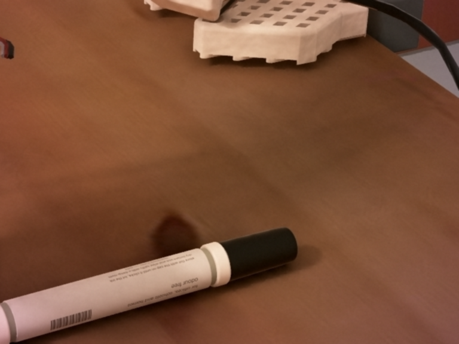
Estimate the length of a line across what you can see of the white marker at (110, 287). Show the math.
Real size ≈ 1.5 cm
Endpoints: (106, 273), (117, 312)
Size in pixels = √((117 - 106)² + (312 - 273)²) = 41 px
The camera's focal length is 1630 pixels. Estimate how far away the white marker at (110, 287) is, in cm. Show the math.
Distance from the camera = focal length · real size / size in pixels = 1630 · 1.5 / 41 = 59.6 cm
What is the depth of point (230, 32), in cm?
76.8
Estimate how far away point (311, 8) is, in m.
0.788
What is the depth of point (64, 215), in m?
0.666
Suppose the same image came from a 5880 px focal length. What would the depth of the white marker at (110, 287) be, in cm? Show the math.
Distance from the camera = focal length · real size / size in pixels = 5880 · 1.5 / 41 = 215.1 cm
